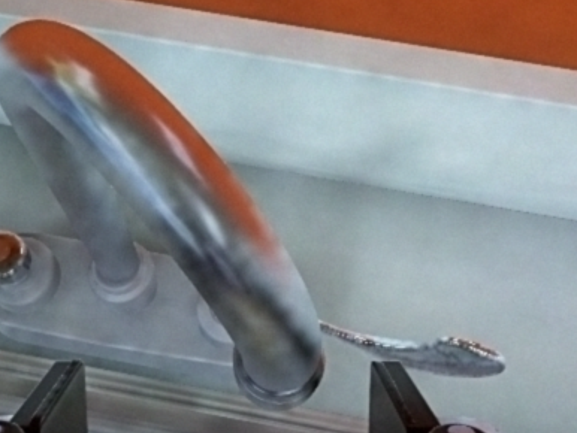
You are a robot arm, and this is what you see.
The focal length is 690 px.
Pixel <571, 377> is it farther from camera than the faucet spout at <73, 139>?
Yep
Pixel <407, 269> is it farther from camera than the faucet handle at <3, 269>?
Yep
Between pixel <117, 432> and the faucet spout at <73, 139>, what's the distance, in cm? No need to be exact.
24 centimeters
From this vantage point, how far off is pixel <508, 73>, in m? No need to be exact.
0.29 meters
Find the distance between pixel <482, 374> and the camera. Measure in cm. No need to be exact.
26 centimeters
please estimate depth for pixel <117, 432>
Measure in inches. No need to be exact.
13 inches
